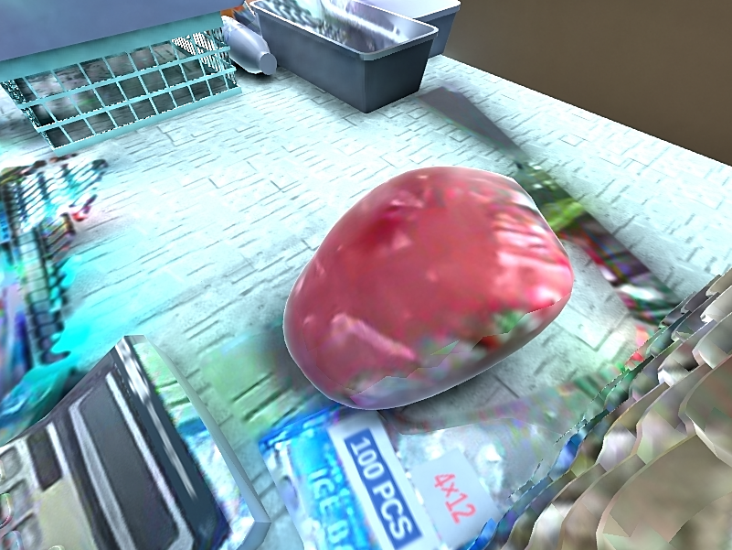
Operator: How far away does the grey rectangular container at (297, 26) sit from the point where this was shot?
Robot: About 434 millimetres
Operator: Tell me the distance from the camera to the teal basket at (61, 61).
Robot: About 336 millimetres
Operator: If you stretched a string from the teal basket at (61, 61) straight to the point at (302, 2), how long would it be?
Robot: About 371 millimetres
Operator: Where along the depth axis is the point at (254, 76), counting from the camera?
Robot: About 513 millimetres
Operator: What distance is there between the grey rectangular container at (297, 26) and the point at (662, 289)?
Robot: About 500 millimetres
